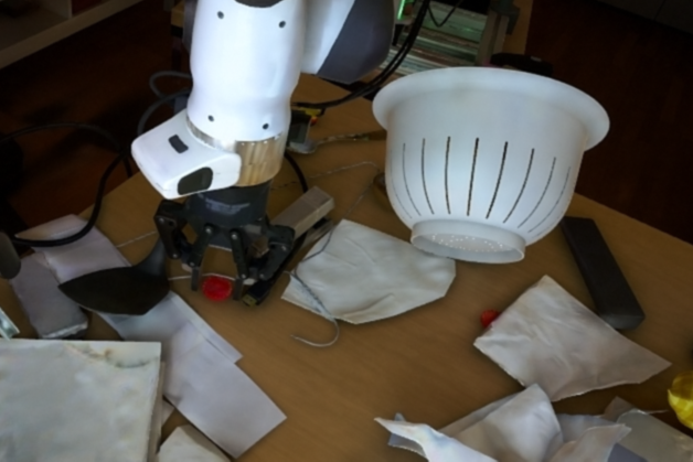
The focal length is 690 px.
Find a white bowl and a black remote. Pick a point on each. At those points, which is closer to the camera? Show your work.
White bowl: pixel (539, 119), depth ~ 69.9 cm
Black remote: pixel (605, 278), depth ~ 82.0 cm
Depths: 69.9 < 82.0
Answer: white bowl
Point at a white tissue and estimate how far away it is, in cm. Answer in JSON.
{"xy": [546, 341], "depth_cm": 74.7}
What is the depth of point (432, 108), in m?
0.73
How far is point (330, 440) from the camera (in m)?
0.63
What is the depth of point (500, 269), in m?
0.84
